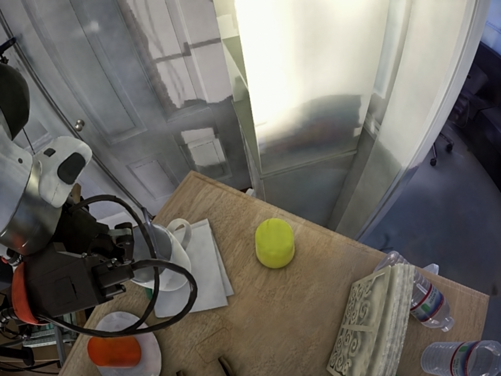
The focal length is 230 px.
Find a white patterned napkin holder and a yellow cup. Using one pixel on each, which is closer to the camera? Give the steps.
White patterned napkin holder: pixel (332, 365), depth ≈ 26.7 cm
Yellow cup: pixel (271, 231), depth ≈ 35.4 cm
Depths: 26.7 < 35.4
Closer to the camera: white patterned napkin holder
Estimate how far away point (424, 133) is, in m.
0.360
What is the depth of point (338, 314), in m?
0.335
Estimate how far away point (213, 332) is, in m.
0.344
